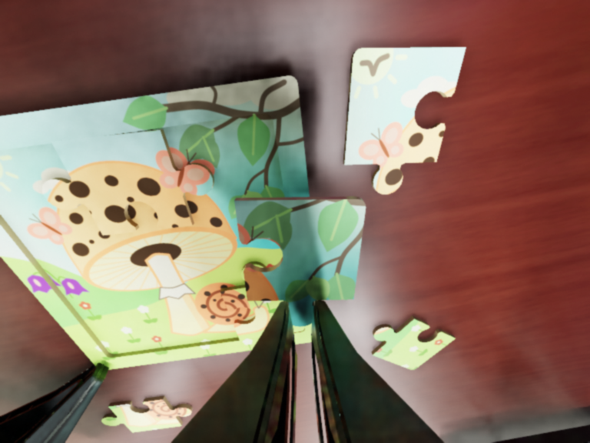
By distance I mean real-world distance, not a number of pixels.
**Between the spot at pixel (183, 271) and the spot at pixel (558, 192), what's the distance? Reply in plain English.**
approx 0.192 m

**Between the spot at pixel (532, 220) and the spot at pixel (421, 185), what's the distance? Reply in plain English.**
approx 0.069 m

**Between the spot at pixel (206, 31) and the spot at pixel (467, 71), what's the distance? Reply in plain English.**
approx 0.097 m

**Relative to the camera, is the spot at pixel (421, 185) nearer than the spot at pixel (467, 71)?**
no

